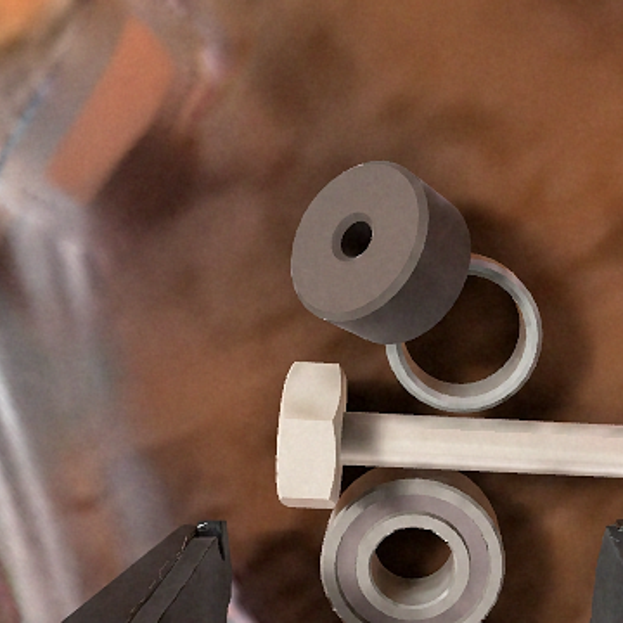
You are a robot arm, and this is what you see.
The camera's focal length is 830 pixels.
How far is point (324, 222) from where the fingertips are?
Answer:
Around 41 millimeters.
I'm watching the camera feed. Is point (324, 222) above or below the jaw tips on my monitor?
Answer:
Above.
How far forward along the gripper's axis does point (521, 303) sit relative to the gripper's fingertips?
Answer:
Around 10 millimeters.
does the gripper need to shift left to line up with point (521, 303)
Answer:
No.
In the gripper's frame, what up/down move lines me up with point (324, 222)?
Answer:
Up 39 millimeters.
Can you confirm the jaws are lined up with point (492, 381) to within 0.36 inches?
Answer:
No.
